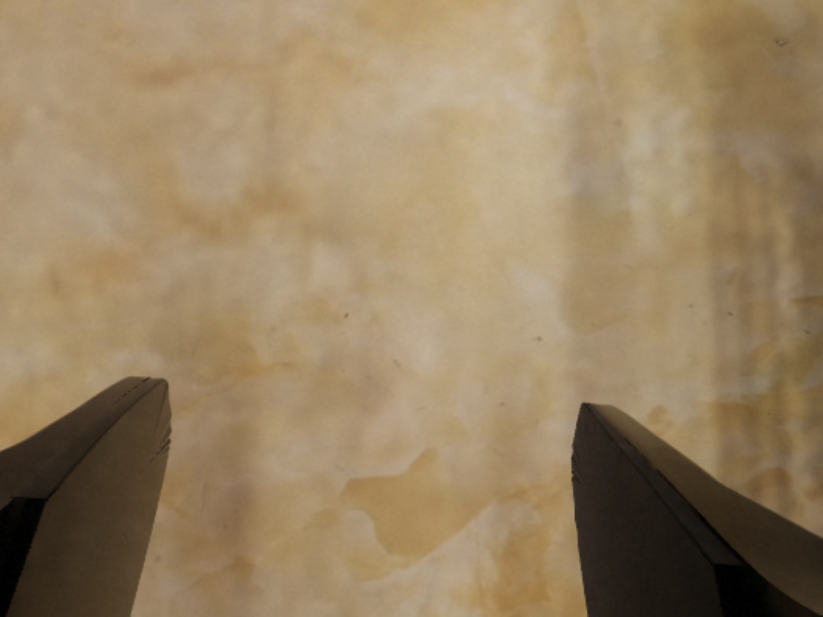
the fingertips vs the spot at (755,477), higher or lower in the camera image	higher
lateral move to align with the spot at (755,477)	116 mm to the right
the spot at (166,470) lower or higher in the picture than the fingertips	lower
